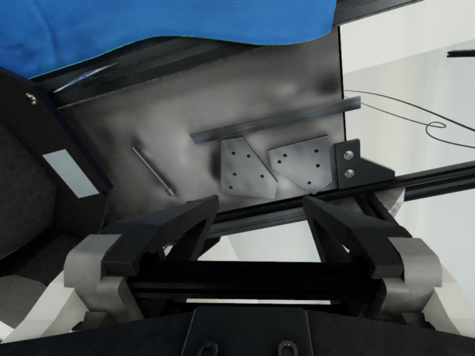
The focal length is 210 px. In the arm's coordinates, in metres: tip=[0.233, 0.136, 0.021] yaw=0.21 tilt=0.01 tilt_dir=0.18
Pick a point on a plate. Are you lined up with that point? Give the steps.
Plate: at (241, 162)
Spot straight below the gripper: (262, 167)
Error right in the picture ≈ -0.020 m
Error up in the picture ≈ 0.005 m
Picture right, in the arm's axes = (cos(yaw), sin(yaw)) = (cos(0.21), sin(0.21)) = (0.978, 0.208)
Picture up, in the arm's axes = (-sin(yaw), cos(yaw)) = (-0.208, 0.978)
Move = error right × picture right + error up × picture up = -0.020 × (0.978, 0.208) + 0.005 × (-0.208, 0.978) = (-0.021, 0.001) m
Goal = tip + move = (0.233, 0.136) + (-0.021, 0.001) = (0.212, 0.137) m
Distance to move = √((-0.021)² + 0.001²) = 0.021 m
Lined up (within 0.02 m)? 0.021 ≥ 0.02, so no
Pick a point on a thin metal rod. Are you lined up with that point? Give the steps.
Thin metal rod: at (170, 190)
Spot straight below the gripper: (262, 167)
Error right in the picture ≈ -0.098 m
Error up in the picture ≈ -0.027 m
Picture right, in the arm's axes = (cos(yaw), sin(yaw)) = (cos(0.21), sin(0.21)) = (0.978, 0.208)
Picture up, in the arm's axes = (-sin(yaw), cos(yaw)) = (-0.208, 0.978)
Move = error right × picture right + error up × picture up = -0.098 × (0.978, 0.208) + (-0.027) × (-0.208, 0.978) = (-0.090, -0.047) m
Goal = tip + move = (0.233, 0.136) + (-0.090, -0.047) = (0.143, 0.089) m
Distance to move = √((-0.090)² + (-0.047)²) = 0.102 m
Lined up (within 0.02 m)? 0.102 ≥ 0.02, so no
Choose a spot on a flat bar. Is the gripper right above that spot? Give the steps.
Flat bar: at (295, 115)
Spot straight below the gripper: (262, 167)
Error right in the picture ≈ 0.030 m
Error up in the picture ≈ 0.051 m
Picture right, in the arm's axes = (cos(yaw), sin(yaw)) = (cos(0.21), sin(0.21)) = (0.978, 0.208)
Picture up, in the arm's axes = (-sin(yaw), cos(yaw)) = (-0.208, 0.978)
Move = error right × picture right + error up × picture up = 0.030 × (0.978, 0.208) + 0.051 × (-0.208, 0.978) = (0.019, 0.056) m
Goal = tip + move = (0.233, 0.136) + (0.019, 0.056) = (0.252, 0.192) m
Distance to move = √(0.019² + 0.056²) = 0.059 m
Lined up (within 0.02 m)? 0.059 ≥ 0.02, so no
